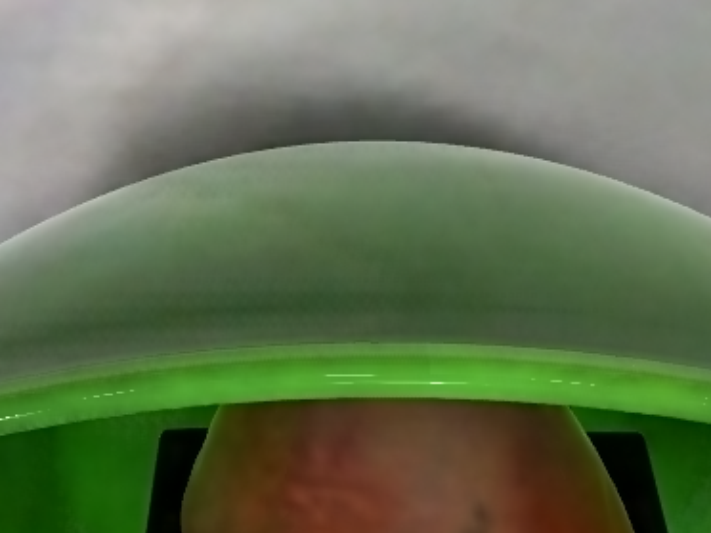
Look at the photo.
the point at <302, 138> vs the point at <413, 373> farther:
The point at <302, 138>.
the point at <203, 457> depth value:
0.13 m.
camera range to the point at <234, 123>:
0.14 m.
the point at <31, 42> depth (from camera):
0.14 m.
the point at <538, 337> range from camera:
0.08 m.
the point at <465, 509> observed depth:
0.11 m.
